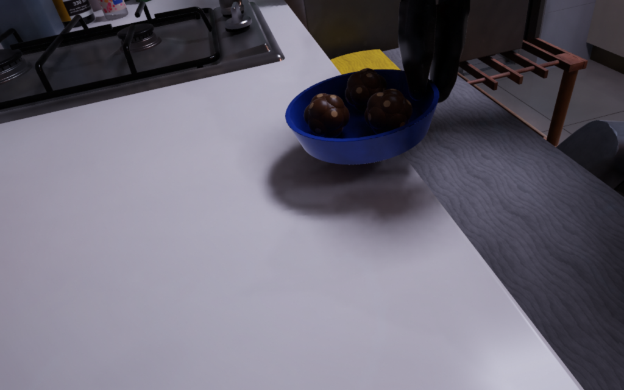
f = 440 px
distance camera the lumpy brown ball seen at x=320, y=110
Report lengths in inches. Round it. -> About 11 inches
What's the z-distance of the spot at pixel x=524, y=280 from the camera (inches)? Round it. -> About 13 inches
Please compare the spot at pixel x=491, y=236 and the spot at pixel x=278, y=52 and say which is nearer to the camera. -> The spot at pixel x=491, y=236
What distance is the spot at pixel x=275, y=8 from the camera at (inches)? Round it. -> About 28 inches
what depth is the spot at pixel x=616, y=305 at
Report lengths in inches. Round it. -> About 12 inches
The spot at pixel x=209, y=181 is how far from the camera (inches)? Round it. -> About 13 inches
please estimate depth for the spot at pixel x=307, y=91
Report lengths in inches. Round it. -> About 13 inches
